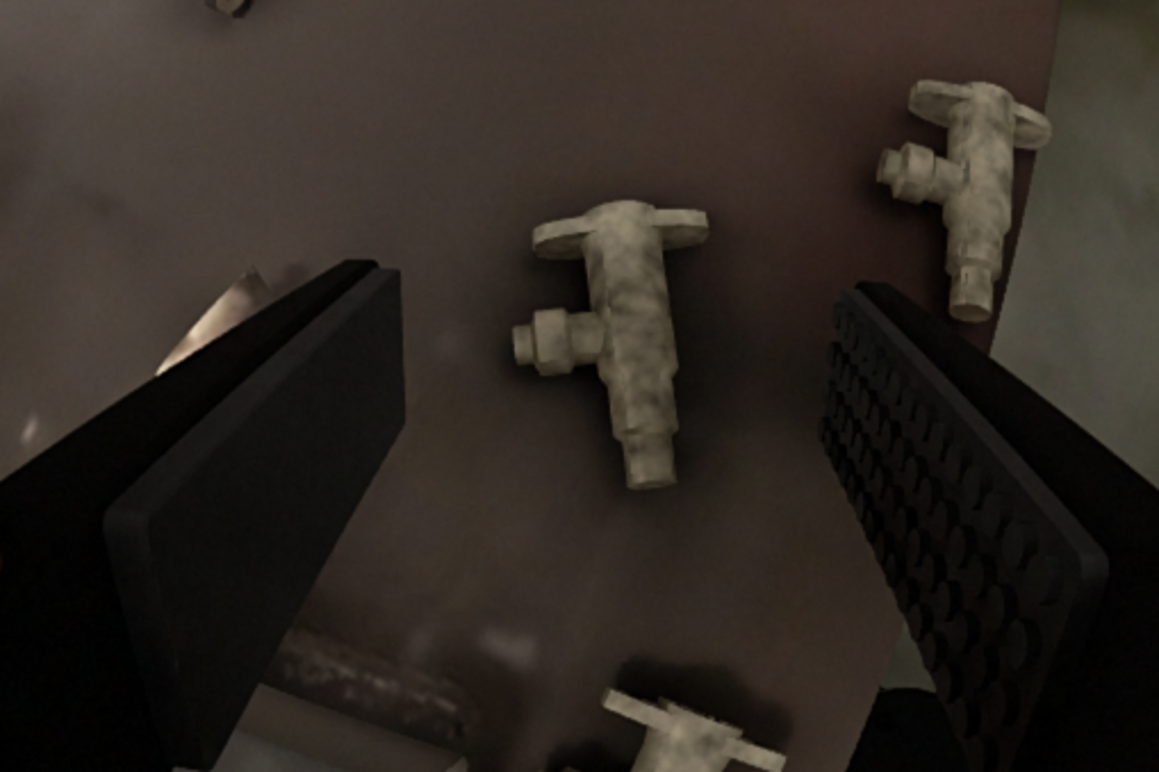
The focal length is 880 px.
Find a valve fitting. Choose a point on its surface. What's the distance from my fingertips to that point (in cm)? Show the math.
Where the fingertips would meet: pixel (613, 347), depth ≈ 10.9 cm
Valve fitting: pixel (615, 247), depth ≈ 15.2 cm
Ahead = object depth - fingertip depth = 15.2 - 10.9 = 4.3 cm
Right of the fingertips ≈ 0.2 cm
Down from the fingertips ≈ -2.0 cm
Distance = √(ahead² + right² + down²) = √(4.3² + 0.2² + (-2.0)²) = 4.7 cm
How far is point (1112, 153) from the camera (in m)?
1.067
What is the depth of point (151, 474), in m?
0.050
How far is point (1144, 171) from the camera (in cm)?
106.0
